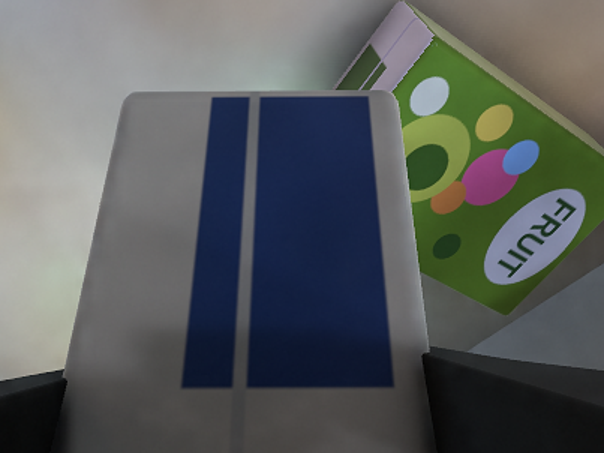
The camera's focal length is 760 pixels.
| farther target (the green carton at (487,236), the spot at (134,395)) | green carton at (487,236) |
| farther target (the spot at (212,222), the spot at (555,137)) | spot at (555,137) |
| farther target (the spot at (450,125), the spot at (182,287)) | spot at (450,125) |
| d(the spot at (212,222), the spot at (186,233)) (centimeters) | 0.3 |
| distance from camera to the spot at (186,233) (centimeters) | 9.0 |
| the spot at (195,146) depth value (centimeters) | 9.9 |
